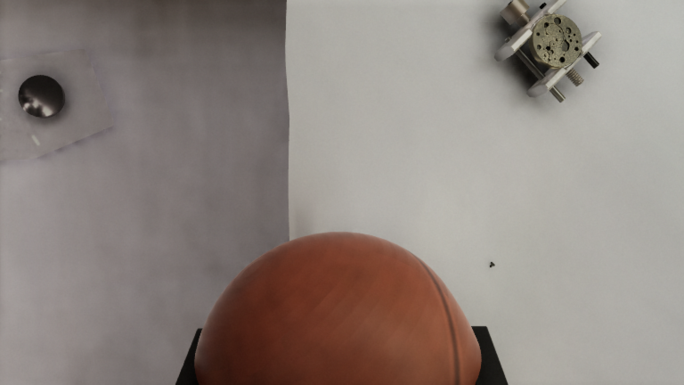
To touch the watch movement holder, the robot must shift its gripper 6.7 centimetres to the right, 6.2 centimetres up and 7.1 centimetres forward.
